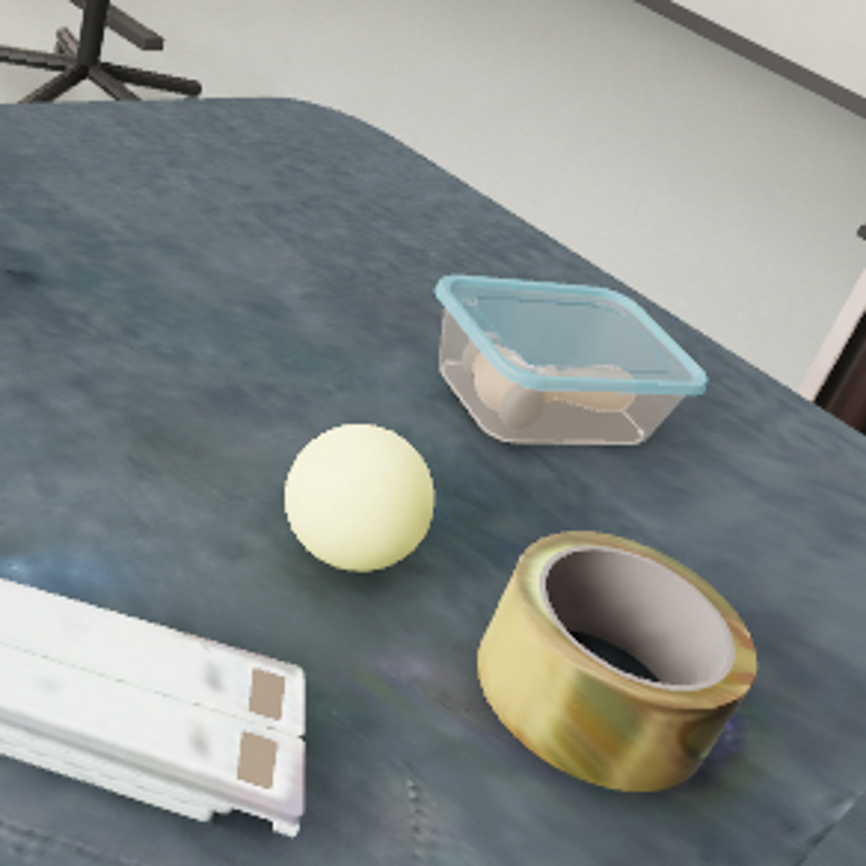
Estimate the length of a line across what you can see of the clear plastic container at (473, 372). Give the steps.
True size ≈ 14.7 cm
Edges: (439, 362), (648, 438)
Apparent size = √((648 - 439)² + (438 - 362)²) = 222 px
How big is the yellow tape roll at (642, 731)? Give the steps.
True size ≈ 11.3 cm
Edges: (498, 605), (729, 720)
Apparent size = √((729 - 498)² + (720 - 605)²) = 258 px
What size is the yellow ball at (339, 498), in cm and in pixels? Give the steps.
True size ≈ 7.1 cm
Edges: (284, 498), (432, 498)
Apparent size = 432 - 284 = 148 px
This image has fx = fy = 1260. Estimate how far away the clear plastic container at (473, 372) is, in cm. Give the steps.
Distance = focal length · true size / apparent size = 1260 · 14.7 / 222 = 83.4 cm
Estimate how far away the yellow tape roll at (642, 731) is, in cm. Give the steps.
Distance = focal length · true size / apparent size = 1260 · 11.3 / 258 = 55.2 cm
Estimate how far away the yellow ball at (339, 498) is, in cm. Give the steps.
Distance = focal length · true size / apparent size = 1260 · 7.1 / 148 = 60.4 cm
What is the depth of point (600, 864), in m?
0.523
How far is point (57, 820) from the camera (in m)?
0.459
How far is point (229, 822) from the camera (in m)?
0.482
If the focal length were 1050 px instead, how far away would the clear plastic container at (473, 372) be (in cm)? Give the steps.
Distance = focal length · true size / apparent size = 1050 · 14.7 / 222 = 69.5 cm
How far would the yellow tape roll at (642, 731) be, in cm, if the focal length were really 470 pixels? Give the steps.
Distance = focal length · true size / apparent size = 470 · 11.3 / 258 = 20.6 cm
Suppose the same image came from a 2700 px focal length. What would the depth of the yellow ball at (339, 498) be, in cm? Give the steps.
Distance = focal length · true size / apparent size = 2700 · 7.1 / 148 = 129.5 cm
